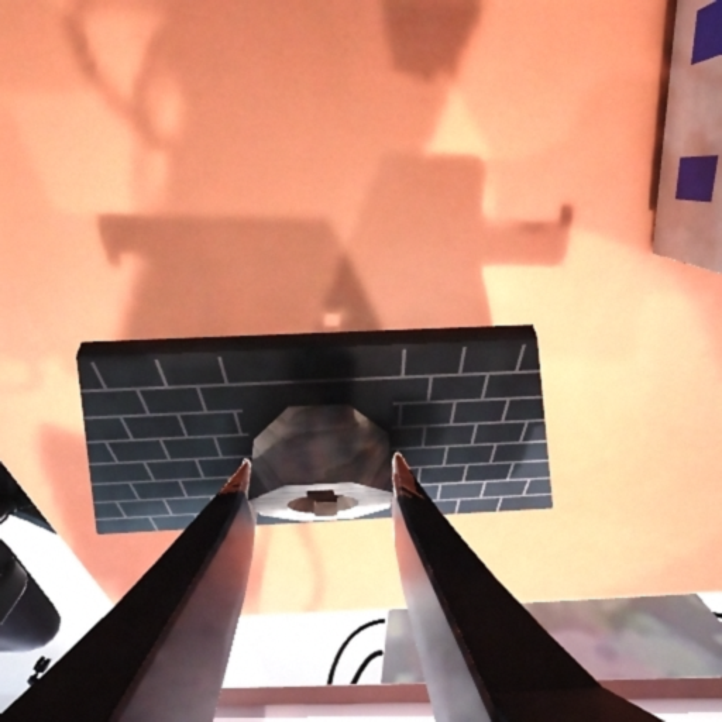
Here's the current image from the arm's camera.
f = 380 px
Question: How far is the spot at (614, 563) from where the picture was taken, in inches?
Answer: approx. 9 inches

Question: Looking at this photo, what's the depth of the roof panel at (284, 420), in inches?
Answer: approx. 4 inches

Question: The spot at (357, 677) and the spot at (467, 380): which of them is farther from the lens?
Answer: the spot at (357, 677)

Question: If I'm looking through this camera, how far away is the spot at (137, 526), in inches?
Answer: approx. 5 inches

Question: Judging from the image, how far is the spot at (614, 563) from the roof panel at (284, 420), in inches?
Answer: approx. 9 inches

Question: Looking at this photo, would you say the spot at (185, 604) is nearer to the camera than the spot at (516, 50)?
Answer: yes

